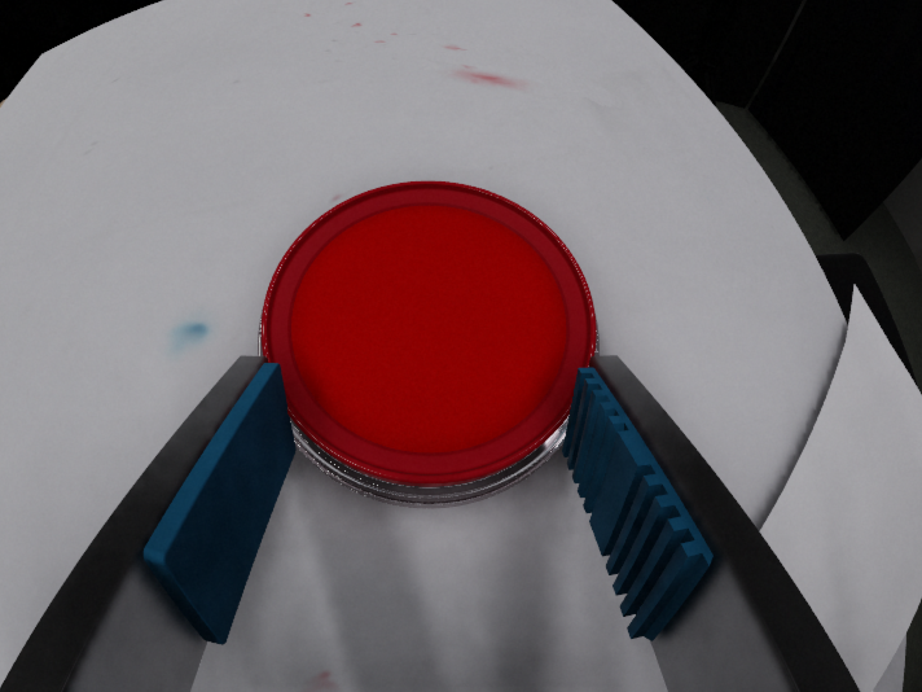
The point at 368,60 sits 0.16 m from the gripper's fingertips.
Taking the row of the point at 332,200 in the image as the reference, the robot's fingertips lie below it.
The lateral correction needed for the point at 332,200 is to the left.
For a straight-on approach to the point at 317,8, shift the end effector 0.07 m to the left and 0.14 m up.
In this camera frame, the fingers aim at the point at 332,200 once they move up.
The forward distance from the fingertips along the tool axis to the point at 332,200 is 0.06 m.
